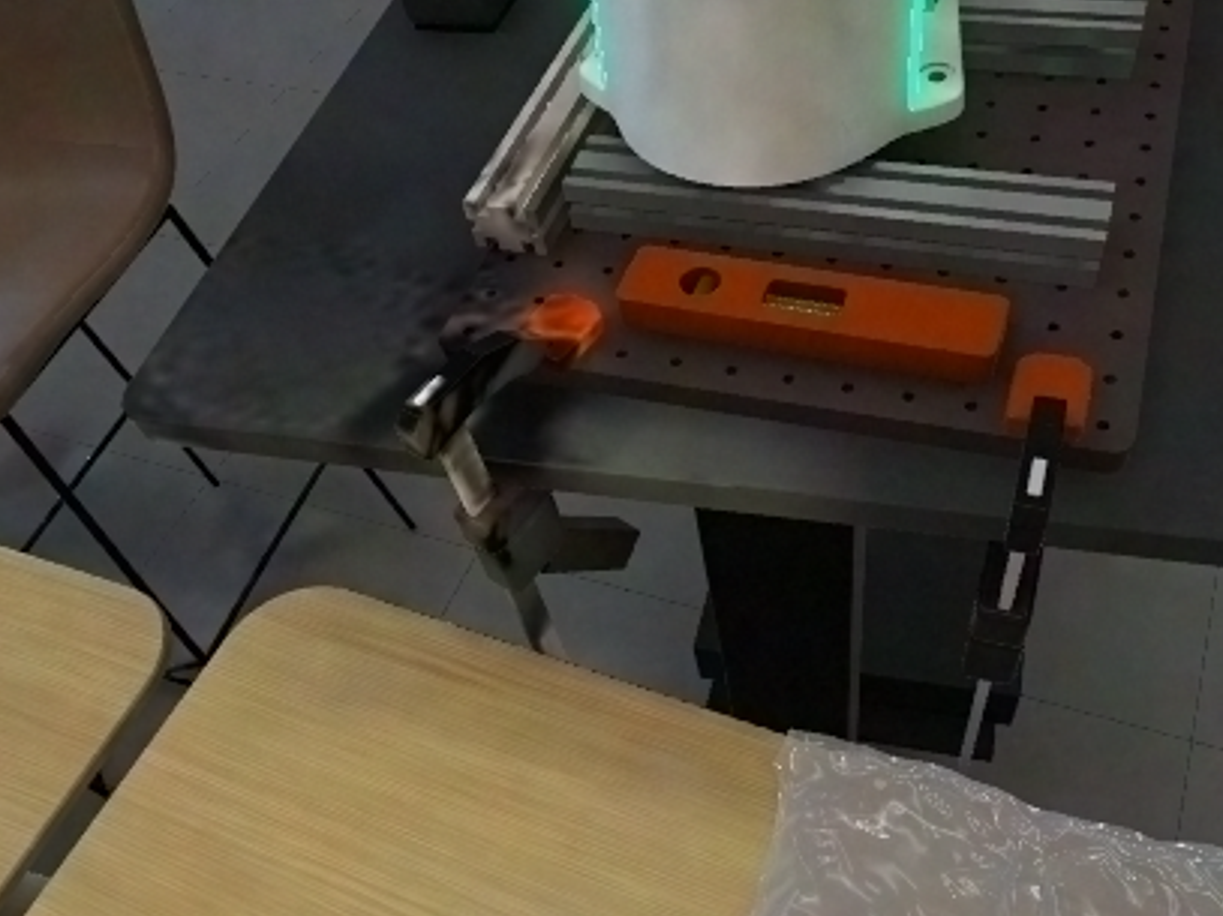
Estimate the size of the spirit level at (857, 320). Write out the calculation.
True size: about 16.5 cm
Edges: (619, 286), (1003, 342)
Apparent size = sqrt((1003 - 619)^2 + (342 - 286)^2) = 388 px
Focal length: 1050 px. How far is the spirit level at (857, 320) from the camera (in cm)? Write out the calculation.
Distance from the camera = focal length * true size / apparent size = 1050 * 16.5 / 388 = 44.7 cm
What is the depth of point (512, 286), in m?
0.496
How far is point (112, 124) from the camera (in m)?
1.255
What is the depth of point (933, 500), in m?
0.417
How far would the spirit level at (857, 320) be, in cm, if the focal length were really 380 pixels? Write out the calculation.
Distance from the camera = focal length * true size / apparent size = 380 * 16.5 / 388 = 16.2 cm
